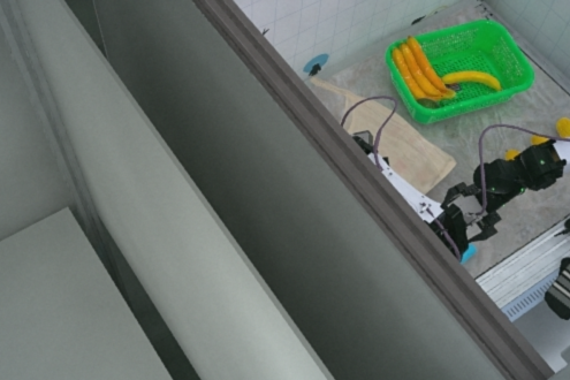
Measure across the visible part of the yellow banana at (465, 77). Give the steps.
Real size ~ 15.5 cm
Edges: (445, 75), (499, 83)
Apparent size = sqrt((499 - 445)**2 + (83 - 75)**2) = 55 px
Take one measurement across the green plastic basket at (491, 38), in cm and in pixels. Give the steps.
Real size ~ 25.2 cm
Edges: (448, 27), (472, 110)
Apparent size = sqrt((472 - 448)**2 + (110 - 27)**2) = 86 px
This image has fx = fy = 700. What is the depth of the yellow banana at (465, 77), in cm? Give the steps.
Depth = focal length * real size / apparent size = 700 * 15.5 / 55 = 197.3 cm
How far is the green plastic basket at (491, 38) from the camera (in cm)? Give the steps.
Depth = focal length * real size / apparent size = 700 * 25.2 / 86 = 205.1 cm
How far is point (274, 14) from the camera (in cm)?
172.3
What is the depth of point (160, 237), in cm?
111.0
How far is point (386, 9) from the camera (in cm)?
200.5
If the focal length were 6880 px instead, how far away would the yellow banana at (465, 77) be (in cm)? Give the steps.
Depth = focal length * real size / apparent size = 6880 * 15.5 / 55 = 1938.9 cm
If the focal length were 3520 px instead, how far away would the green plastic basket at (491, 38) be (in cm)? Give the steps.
Depth = focal length * real size / apparent size = 3520 * 25.2 / 86 = 1031.4 cm
